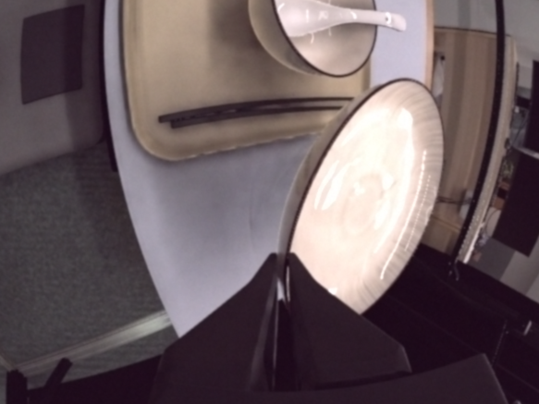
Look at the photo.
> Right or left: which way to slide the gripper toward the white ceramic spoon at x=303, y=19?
right
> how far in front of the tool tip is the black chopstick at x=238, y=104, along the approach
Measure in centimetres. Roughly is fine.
12 centimetres
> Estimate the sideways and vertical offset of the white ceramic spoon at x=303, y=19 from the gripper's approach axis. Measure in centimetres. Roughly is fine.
right by 2 centimetres / up by 14 centimetres
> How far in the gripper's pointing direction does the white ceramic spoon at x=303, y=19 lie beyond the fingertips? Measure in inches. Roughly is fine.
6 inches
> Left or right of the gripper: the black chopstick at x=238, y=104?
left
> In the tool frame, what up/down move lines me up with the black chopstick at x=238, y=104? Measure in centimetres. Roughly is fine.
up by 6 centimetres
